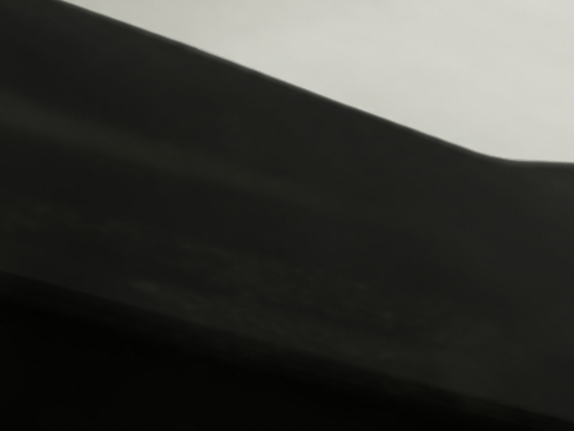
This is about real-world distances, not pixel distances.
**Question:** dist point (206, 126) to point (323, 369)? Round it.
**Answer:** 8 cm

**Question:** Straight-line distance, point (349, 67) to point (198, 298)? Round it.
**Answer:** 20 cm

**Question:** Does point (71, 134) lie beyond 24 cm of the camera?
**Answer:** yes

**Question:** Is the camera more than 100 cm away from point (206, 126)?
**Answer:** no

